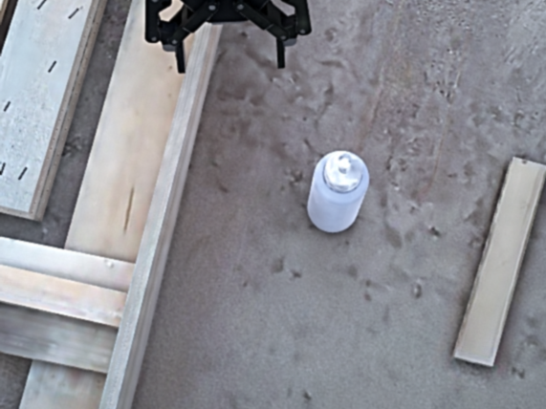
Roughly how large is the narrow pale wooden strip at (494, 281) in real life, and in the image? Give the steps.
True size ≈ 23.2 cm
Edges: (472, 363), (528, 160)
Apparent size = √((528 - 472)² + (363 - 160)²) = 211 px
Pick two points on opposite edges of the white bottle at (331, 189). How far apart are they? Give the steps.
True size ≈ 5.3 cm
Edges: (311, 183), (362, 200)
Apparent size = √((362 - 311)² + (200 - 183)²) = 54 px
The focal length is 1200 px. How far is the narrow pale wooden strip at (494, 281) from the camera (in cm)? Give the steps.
Depth = focal length × true size / apparent size = 1200 × 23.2 / 211 = 131.9 cm
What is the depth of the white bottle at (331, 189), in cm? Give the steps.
Depth = focal length × true size / apparent size = 1200 × 5.3 / 54 = 117.8 cm
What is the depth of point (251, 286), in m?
1.278
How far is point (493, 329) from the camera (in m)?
1.266
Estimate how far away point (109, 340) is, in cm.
119.5
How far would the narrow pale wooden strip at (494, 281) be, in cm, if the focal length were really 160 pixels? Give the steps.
Depth = focal length × true size / apparent size = 160 × 23.2 / 211 = 17.6 cm
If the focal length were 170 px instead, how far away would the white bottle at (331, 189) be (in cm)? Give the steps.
Depth = focal length × true size / apparent size = 170 × 5.3 / 54 = 16.7 cm
